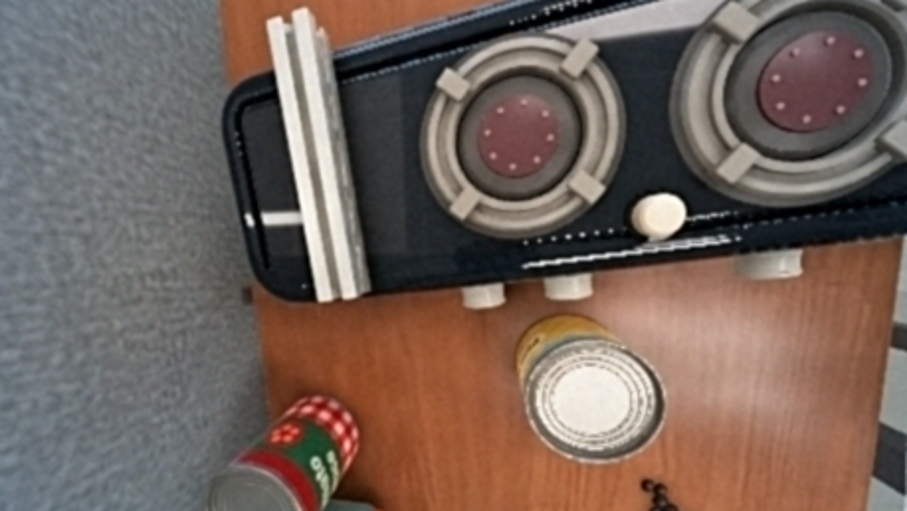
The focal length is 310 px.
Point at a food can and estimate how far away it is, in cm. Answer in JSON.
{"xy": [282, 506], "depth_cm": 18.0}
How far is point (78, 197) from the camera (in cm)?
14.9
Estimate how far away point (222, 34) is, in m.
0.237
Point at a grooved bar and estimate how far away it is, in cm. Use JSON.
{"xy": [303, 40], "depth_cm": 14.1}
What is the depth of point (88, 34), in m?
0.155
